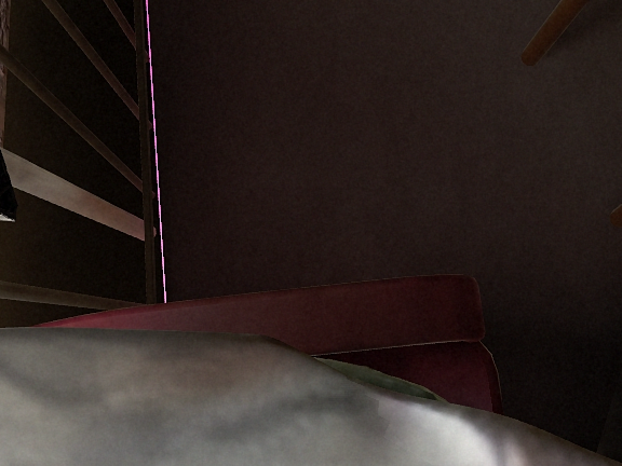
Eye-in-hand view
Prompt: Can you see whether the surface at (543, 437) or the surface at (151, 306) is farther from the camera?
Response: The surface at (151, 306).

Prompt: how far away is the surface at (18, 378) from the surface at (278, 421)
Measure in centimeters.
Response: About 7.2 cm.

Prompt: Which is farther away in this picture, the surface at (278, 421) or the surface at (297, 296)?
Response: The surface at (297, 296).

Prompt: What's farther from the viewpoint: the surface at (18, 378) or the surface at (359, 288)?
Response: The surface at (359, 288).

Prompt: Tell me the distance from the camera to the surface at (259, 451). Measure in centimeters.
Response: About 20.6 cm.

